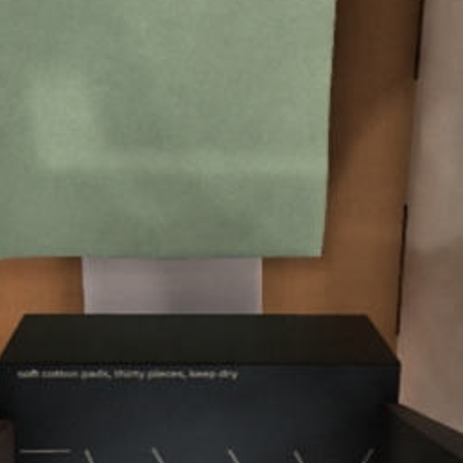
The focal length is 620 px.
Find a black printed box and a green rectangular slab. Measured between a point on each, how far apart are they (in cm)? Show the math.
Black printed box: at (144, 397), depth ≈ 10.4 cm
Green rectangular slab: at (221, 17), depth ≈ 12.4 cm
Difference in the image plane ≈ 7.0 cm
Depth difference = 12.4 - 10.4 = 2.0 cm
Distance = √(difference in the image plane² + depth difference²) = √(7.0² + 2.0²) = 7.3 cm
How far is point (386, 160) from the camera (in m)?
0.15
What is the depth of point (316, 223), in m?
0.13
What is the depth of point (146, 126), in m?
0.13
